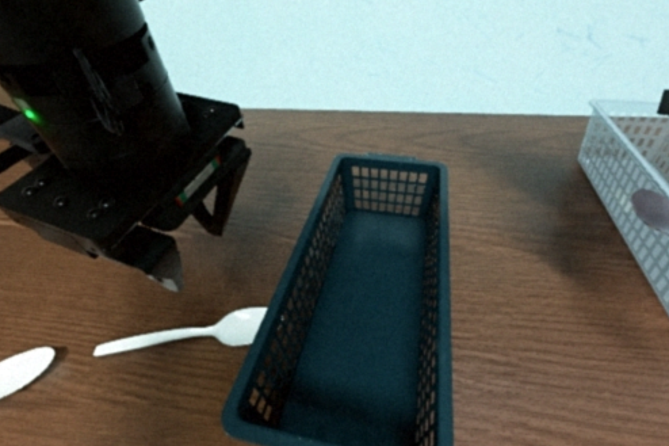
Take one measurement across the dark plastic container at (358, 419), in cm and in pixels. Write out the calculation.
Actual span ≈ 13.1 cm
Opposite edges: (262, 319), (450, 319)
Span in pixels = 450 − 262 = 188 px
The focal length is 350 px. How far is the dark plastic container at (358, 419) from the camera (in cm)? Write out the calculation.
Distance = focal length × actual span ÷ span in pixels = 350 × 13.1 ÷ 188 = 24.4 cm
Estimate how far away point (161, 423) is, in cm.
26.5
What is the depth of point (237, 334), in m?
0.32
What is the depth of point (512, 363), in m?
0.29
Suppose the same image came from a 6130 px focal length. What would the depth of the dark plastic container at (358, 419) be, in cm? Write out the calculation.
Distance = focal length × actual span ÷ span in pixels = 6130 × 13.1 ÷ 188 = 427.1 cm
